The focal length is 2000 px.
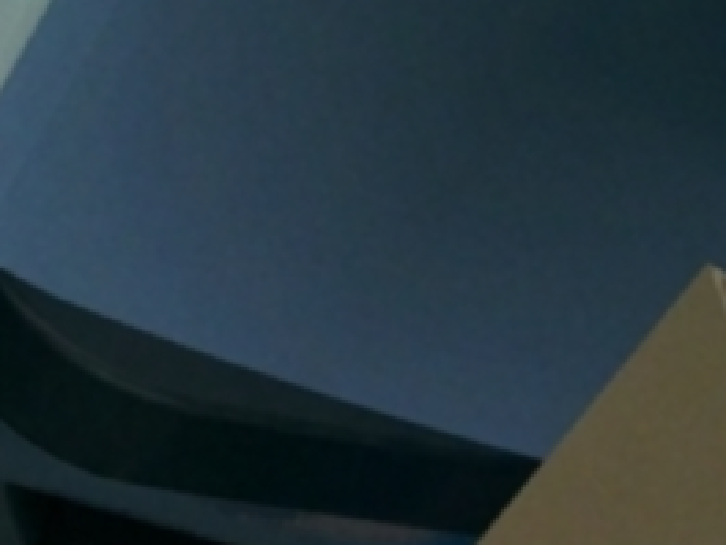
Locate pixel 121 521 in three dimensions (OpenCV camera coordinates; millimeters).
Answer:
(-81, 84, 666)

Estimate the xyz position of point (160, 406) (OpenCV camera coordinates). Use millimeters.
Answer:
(-56, 37, 554)

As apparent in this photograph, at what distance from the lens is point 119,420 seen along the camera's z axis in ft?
1.817

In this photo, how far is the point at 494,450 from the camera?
0.640 meters

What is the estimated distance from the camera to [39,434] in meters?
0.556

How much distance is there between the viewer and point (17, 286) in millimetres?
555

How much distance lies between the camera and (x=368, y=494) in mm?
618

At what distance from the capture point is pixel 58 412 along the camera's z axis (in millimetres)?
552

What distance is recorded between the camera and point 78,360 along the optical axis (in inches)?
21.49

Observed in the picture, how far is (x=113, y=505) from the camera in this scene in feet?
2.045

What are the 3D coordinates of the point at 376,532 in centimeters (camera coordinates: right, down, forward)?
(0.5, 8.5, 65.1)

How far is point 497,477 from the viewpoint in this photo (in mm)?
640
